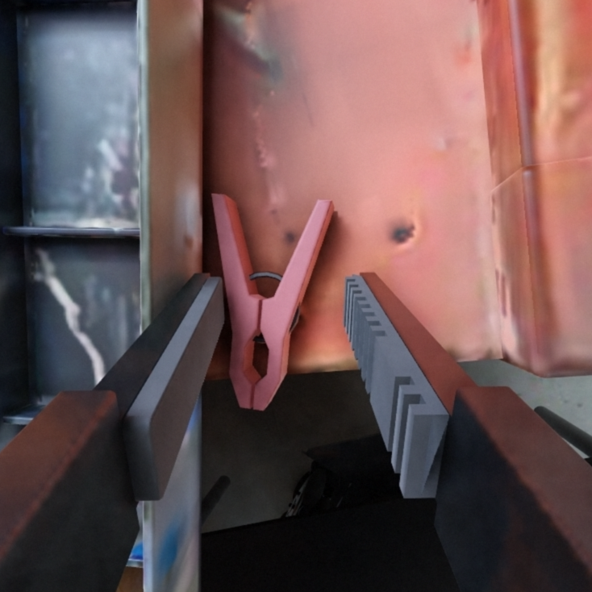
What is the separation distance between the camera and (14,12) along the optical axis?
10.0cm

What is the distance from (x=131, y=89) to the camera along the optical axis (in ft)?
0.33

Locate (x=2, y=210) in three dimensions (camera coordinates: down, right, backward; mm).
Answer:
(-21, -73, -98)

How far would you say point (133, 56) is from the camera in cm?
9.9

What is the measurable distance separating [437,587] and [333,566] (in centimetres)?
10.0

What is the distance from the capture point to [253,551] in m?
0.41

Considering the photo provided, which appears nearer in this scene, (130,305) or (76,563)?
(76,563)

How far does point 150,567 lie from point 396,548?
1.265 feet

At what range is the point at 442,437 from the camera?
4.5cm

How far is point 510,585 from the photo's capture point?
32 mm

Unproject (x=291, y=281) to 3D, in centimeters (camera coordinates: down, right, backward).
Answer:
(-0.3, -0.1, -9.5)

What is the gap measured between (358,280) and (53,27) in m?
0.10

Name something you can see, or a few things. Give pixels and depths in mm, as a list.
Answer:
- pink clothes peg [238,269]: 97 mm

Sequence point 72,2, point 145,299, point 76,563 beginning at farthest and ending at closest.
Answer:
point 72,2 → point 145,299 → point 76,563

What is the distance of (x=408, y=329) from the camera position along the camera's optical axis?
65mm

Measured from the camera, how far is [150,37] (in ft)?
0.24

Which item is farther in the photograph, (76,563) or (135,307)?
(135,307)
